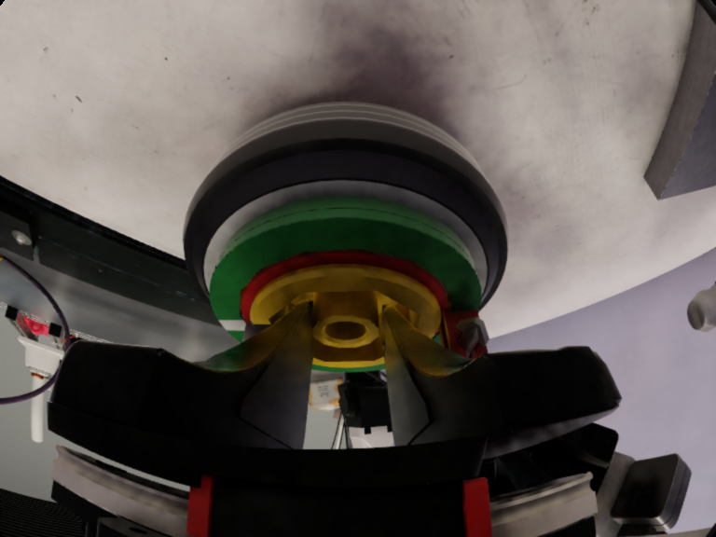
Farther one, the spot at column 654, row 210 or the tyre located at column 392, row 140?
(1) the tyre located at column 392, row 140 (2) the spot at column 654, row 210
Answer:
(2)
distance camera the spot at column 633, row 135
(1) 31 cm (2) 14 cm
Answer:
(2)
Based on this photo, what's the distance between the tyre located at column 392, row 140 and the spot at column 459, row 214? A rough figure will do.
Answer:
4 cm
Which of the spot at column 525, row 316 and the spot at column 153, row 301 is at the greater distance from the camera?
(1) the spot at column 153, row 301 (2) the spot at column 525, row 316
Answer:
(2)
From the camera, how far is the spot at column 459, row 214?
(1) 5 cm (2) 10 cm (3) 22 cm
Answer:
(2)
